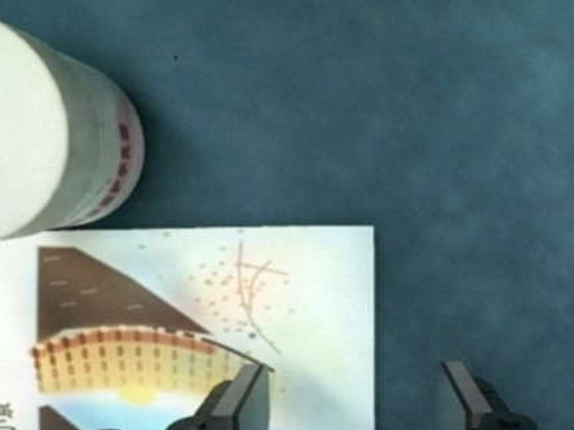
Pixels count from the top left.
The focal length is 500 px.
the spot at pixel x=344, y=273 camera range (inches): 6
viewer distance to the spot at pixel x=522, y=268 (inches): 6
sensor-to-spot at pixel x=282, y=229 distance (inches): 6
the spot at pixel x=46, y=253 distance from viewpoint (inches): 7
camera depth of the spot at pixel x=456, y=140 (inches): 6
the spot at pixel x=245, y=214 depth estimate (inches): 7
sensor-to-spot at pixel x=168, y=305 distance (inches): 7
